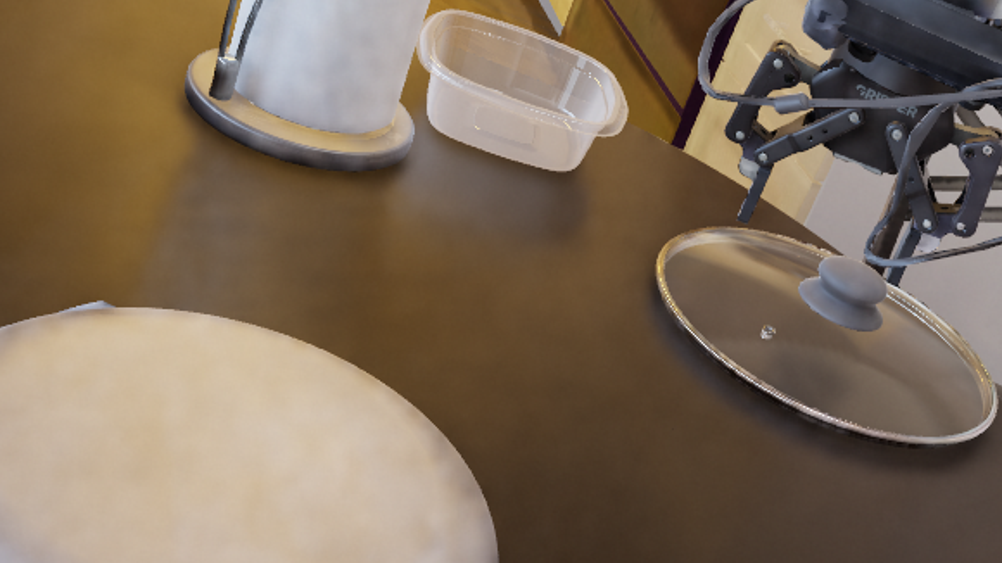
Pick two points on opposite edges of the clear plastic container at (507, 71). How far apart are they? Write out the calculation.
Actual size ≈ 16.4 cm
Opposite edges: (420, 61), (621, 128)
Apparent size = sqrt((621 - 420)^2 + (128 - 61)^2) = 212 px
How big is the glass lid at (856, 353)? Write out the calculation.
Actual size ≈ 26.5 cm
Opposite edges: (663, 248), (989, 426)
Apparent size = sqrt((989 - 663)^2 + (426 - 248)^2) = 371 px
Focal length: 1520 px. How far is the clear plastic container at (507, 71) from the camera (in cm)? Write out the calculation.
Depth = focal length * actual size / apparent size = 1520 * 16.4 / 212 = 117.6 cm
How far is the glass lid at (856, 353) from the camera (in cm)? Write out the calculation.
Depth = focal length * actual size / apparent size = 1520 * 26.5 / 371 = 108.6 cm
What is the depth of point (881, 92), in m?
0.832
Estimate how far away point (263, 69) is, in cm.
106.4
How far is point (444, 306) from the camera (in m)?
0.969
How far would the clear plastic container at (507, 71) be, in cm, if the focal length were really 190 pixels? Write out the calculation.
Depth = focal length * actual size / apparent size = 190 * 16.4 / 212 = 14.7 cm
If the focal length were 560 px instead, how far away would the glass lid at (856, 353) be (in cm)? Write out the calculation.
Depth = focal length * actual size / apparent size = 560 * 26.5 / 371 = 40.0 cm
